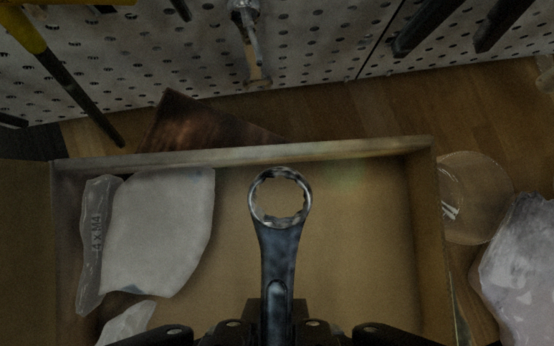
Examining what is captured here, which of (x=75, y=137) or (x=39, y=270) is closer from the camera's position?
(x=39, y=270)

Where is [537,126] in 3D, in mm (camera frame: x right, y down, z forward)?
(314, -56, 417)

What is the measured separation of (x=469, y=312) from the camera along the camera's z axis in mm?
406

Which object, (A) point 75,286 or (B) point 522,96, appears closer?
(A) point 75,286

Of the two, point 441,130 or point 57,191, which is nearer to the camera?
point 57,191

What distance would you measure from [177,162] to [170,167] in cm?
2.8

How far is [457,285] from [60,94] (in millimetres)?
467

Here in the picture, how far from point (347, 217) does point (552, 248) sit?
26.9 cm

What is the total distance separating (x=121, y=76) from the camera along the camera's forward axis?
0.322 metres

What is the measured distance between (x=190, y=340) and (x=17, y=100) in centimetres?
33.6

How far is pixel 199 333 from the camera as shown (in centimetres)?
25.8

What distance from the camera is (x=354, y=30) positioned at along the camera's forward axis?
0.291 m

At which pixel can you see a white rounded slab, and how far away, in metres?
(160, 201), 0.237 metres

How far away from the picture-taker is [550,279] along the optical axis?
372mm

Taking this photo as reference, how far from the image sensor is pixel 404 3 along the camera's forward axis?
25.4 cm

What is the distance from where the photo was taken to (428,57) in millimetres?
380

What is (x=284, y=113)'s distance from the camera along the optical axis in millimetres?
420

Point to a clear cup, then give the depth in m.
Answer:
[470,177], 0.377 m

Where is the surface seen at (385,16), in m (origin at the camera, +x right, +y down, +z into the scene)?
(0.085, -0.124, 0.272)

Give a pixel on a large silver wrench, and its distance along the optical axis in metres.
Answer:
(276, 299), 0.144 metres
